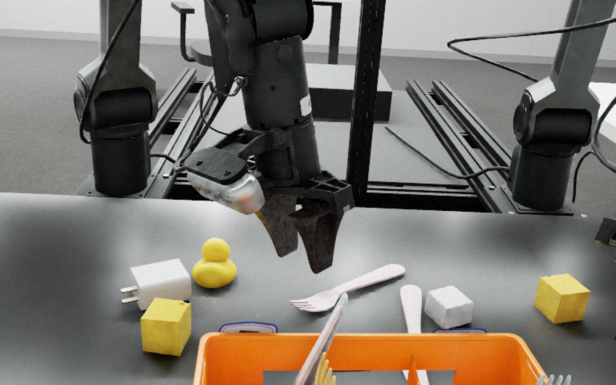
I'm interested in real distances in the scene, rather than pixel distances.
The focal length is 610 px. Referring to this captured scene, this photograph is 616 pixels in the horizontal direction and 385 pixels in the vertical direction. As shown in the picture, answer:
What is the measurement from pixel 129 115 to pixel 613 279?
63.0cm

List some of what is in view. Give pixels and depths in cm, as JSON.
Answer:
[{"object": "white block", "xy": [451, 301], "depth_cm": 59.8}, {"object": "yellow rubber duck", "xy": [213, 271], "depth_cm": 63.5}, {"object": "yellow cube", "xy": [176, 318], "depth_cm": 53.1}, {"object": "pale pink knife", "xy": [414, 311], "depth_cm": 61.4}, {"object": "white pink fork", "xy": [327, 297], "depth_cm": 63.1}, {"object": "yellow fork", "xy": [319, 378], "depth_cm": 32.0}]

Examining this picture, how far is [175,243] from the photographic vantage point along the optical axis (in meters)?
0.729

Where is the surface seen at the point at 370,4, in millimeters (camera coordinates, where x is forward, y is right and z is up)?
(813, 82, 249)

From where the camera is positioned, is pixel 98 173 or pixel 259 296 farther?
pixel 98 173

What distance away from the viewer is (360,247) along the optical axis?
74.5 cm

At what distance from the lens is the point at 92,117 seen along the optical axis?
0.780 meters

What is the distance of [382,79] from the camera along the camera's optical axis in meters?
1.460

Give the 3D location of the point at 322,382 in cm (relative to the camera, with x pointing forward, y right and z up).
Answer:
(31.4, 0.7, -9.7)

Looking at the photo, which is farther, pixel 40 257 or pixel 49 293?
pixel 40 257

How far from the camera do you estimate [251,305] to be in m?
0.618

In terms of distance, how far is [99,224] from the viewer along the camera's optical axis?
30.01 inches

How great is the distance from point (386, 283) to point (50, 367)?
343 mm

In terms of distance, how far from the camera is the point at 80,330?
567 mm

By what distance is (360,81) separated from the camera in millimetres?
854

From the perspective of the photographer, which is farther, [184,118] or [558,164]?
[184,118]

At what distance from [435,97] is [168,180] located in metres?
0.967

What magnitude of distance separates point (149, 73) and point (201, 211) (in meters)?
0.195
